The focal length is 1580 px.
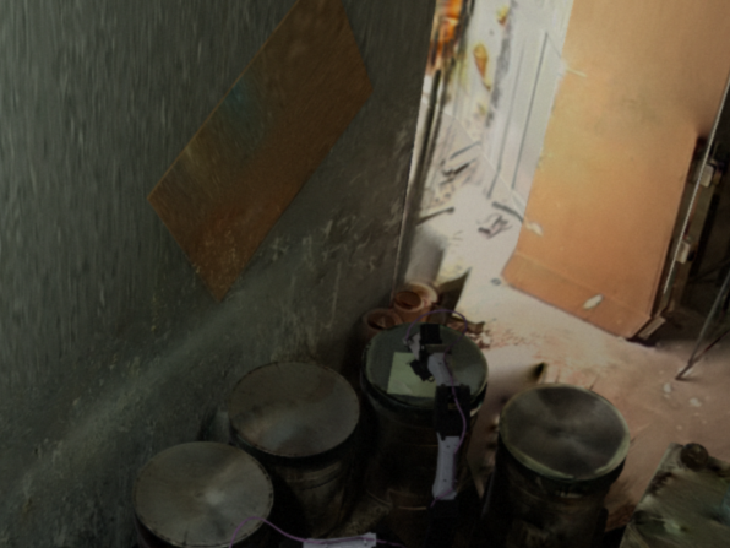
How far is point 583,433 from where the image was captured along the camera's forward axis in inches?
183.64

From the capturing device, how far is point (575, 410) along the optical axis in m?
4.734

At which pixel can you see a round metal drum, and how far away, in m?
[277,406], 4.633 m

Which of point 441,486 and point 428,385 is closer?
point 441,486

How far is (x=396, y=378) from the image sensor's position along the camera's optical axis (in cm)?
473.1

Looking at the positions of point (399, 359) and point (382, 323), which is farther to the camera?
point (382, 323)

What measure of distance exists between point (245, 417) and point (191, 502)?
1.162 ft

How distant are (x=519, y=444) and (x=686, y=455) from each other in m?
0.500

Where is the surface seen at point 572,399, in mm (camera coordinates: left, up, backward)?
(-625, -376, -4765)

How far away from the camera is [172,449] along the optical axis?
4.458m

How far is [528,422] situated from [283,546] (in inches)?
43.06

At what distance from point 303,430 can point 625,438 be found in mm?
947

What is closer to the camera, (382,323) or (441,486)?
(441,486)

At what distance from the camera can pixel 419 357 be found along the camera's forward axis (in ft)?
14.620

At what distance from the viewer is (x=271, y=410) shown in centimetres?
462.0

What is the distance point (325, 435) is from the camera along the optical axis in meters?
4.554

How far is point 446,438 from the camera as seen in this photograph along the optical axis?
425.5 cm

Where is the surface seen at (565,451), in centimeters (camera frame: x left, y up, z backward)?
(-58.2, -51.7, -460.4)
